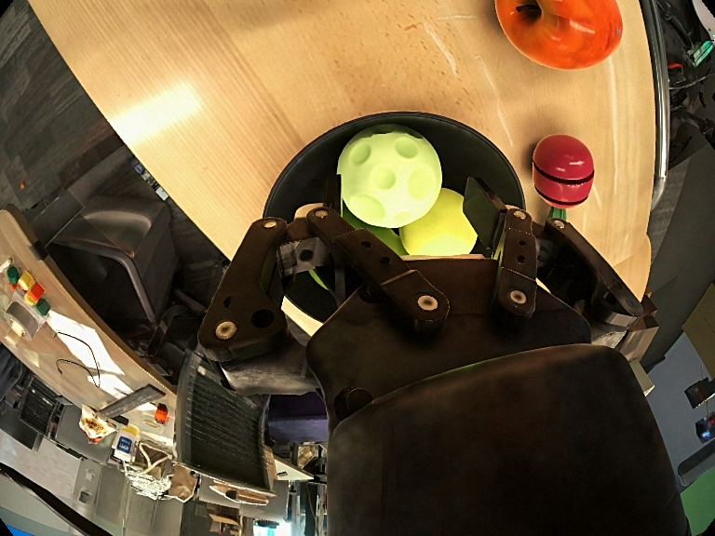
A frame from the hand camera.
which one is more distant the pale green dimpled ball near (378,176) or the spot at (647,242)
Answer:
The spot at (647,242) lies farther out.
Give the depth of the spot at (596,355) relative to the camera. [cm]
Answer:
I'd say 3.5 centimeters.
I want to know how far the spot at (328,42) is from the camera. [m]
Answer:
About 0.153 meters from the camera.
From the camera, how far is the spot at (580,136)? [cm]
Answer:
It's about 19.1 centimeters away.
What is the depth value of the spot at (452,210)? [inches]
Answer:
Close to 7.3 inches.
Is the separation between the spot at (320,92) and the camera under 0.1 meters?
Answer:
No.
